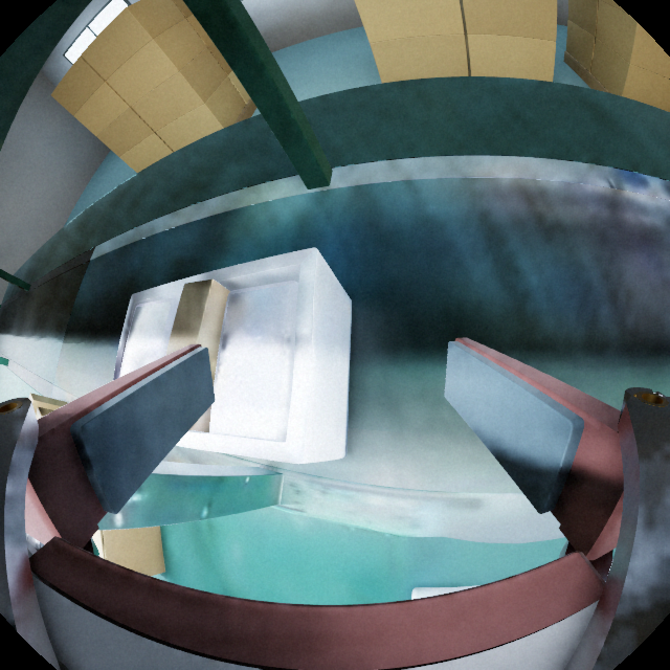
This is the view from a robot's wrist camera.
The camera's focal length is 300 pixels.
The spot at <56, 338> is farther from the camera than the white box at <318, 424> by 420 mm.
Between the spot at <291, 595> and the spot at <531, 532>, the one closer to the camera is the spot at <531, 532>.
Between the spot at <461, 263> and the spot at <179, 333>, the one that comes first in depth is the spot at <179, 333>.
The scene depth at the spot at <120, 545> is 255 mm.
